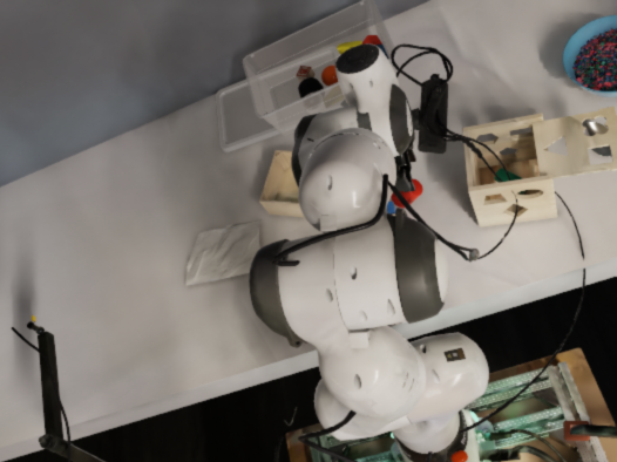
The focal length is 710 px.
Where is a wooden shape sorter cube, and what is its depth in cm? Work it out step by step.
Pixel: (488, 204)
Opposite edges: (537, 113), (550, 218)
Span in pixels = sqrt((550 - 537)^2 + (218 - 113)^2) = 106 px
True span ≈ 19.5 cm
Depth = focal length * true span / span in pixels = 710 * 19.5 / 106 = 130.6 cm
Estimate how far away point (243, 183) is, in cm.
166.8
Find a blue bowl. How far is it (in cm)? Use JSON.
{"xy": [582, 38], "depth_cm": 140.7}
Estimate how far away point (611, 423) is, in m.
1.243
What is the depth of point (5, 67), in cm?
166.7
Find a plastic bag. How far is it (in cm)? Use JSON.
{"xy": [209, 255], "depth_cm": 160.8}
